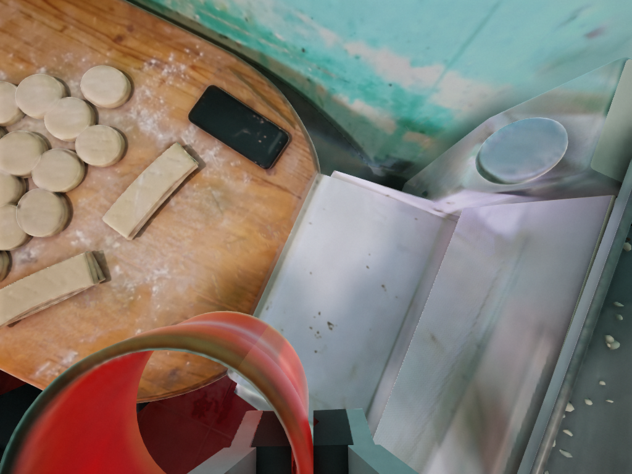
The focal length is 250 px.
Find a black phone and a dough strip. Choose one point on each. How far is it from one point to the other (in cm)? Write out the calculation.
Black phone: at (242, 134), depth ~ 42.0 cm
Dough strip: at (31, 312), depth ~ 38.3 cm
Difference in the image plane ~ 42.0 cm
Depth difference = 42.0 - 38.3 = 3.7 cm
Total distance = sqrt(difference in the image plane**2 + depth difference**2) = sqrt(42.0**2 + 3.7**2) = 42.2 cm
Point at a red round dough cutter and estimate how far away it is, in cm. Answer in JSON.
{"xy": [76, 421], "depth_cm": 7.0}
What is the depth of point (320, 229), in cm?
40.1
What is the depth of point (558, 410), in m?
0.145
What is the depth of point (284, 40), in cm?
40.3
